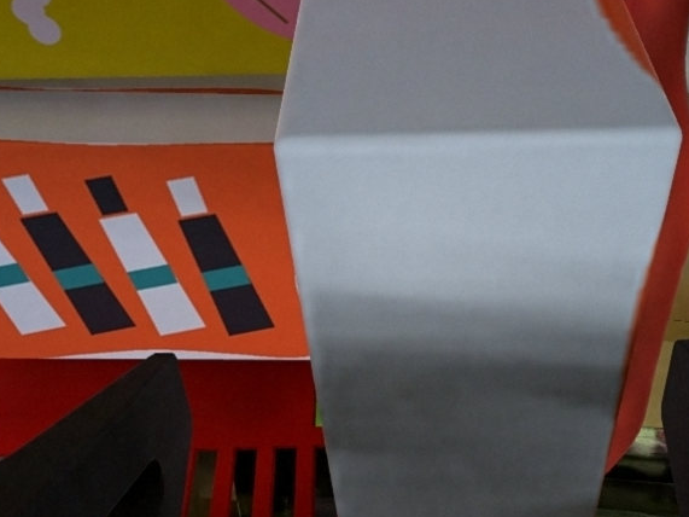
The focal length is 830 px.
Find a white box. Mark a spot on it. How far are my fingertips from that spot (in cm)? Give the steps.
Where the fingertips would meet: at (426, 379), depth ≈ 11.7 cm
White box: at (491, 19), depth ≈ 8.6 cm
Forward = object depth − fingertip depth = 8.6 − 11.7 = -3.1 cm
Right of the fingertips ≈ 0.7 cm
Down from the fingertips ≈ -4.0 cm
Distance = √(forward² + right² + down²) = √((-3.1)² + 0.7² + (-4.0)²) = 5.1 cm
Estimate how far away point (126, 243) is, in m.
0.316
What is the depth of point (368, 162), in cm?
7.2
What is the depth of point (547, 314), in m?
0.085
